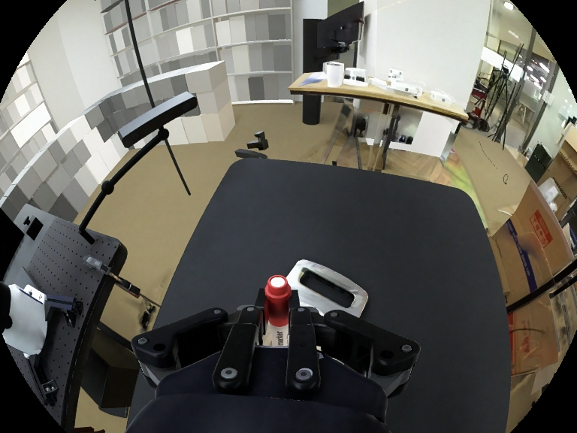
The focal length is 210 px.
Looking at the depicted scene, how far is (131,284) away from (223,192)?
0.315 m

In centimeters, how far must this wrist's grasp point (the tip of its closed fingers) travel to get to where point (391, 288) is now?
25.1

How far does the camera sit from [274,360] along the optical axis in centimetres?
7.4

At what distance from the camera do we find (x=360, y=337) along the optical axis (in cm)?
8.8

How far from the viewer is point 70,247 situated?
366 mm

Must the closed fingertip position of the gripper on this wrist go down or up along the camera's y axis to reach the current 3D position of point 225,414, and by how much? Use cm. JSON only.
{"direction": "up", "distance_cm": 3.3}

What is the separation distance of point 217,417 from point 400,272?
38.6 cm

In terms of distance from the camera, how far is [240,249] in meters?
0.379

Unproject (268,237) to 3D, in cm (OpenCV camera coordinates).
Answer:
(-3.7, 3.9, 39.6)

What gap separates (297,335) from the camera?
3.27 inches

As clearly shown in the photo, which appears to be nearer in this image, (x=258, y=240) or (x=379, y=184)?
(x=258, y=240)

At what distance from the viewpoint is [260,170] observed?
52.1cm

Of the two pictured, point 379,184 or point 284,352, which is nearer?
point 284,352

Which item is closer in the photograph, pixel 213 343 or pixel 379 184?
pixel 213 343

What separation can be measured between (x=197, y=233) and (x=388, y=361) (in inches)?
16.00

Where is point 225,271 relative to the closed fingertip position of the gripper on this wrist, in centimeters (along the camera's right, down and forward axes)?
(-10.3, 2.9, 19.2)

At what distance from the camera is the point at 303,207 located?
44.1 cm

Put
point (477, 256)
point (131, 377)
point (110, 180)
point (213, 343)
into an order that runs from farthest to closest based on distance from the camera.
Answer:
1. point (131, 377)
2. point (110, 180)
3. point (477, 256)
4. point (213, 343)

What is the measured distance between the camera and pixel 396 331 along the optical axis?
10.76 inches

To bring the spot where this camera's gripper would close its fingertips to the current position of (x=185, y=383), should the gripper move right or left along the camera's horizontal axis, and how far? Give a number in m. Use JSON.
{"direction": "left", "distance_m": 0.029}

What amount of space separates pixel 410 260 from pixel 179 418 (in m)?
0.416

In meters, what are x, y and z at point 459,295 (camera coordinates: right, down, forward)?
(0.324, 0.150, 0.294)

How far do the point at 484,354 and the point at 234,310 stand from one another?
0.465 meters

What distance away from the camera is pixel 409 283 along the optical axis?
32.4 centimetres

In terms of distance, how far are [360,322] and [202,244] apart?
35.3cm

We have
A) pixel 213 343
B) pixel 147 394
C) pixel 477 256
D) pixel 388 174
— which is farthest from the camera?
pixel 388 174

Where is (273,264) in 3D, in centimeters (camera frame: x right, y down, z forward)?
(-2.6, 8.3, 35.9)
